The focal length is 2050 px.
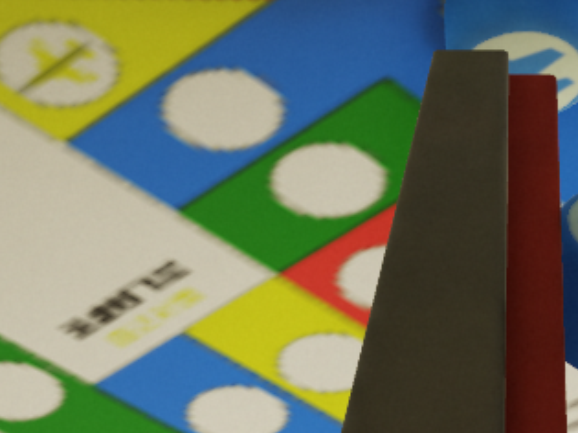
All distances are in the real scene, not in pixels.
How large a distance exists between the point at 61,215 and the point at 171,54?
24 mm

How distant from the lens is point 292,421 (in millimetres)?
218

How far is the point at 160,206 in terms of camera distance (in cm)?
19.1

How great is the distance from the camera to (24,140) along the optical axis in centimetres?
18.4

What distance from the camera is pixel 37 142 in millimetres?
184

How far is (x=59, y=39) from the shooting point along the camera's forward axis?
0.570ft

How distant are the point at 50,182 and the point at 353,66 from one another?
0.031 m

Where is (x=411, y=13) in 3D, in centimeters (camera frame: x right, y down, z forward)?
(1.0, -1.7, 17.1)

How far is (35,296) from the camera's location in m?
0.201

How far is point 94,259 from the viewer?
19.7cm

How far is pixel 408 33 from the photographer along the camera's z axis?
6.79 inches

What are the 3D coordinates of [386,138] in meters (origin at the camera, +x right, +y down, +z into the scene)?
(0.009, -0.007, 0.183)

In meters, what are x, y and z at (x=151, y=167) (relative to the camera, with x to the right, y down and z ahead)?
(-0.012, -0.004, 0.186)

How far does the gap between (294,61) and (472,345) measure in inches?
3.01

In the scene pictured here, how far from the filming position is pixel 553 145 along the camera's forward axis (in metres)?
0.119
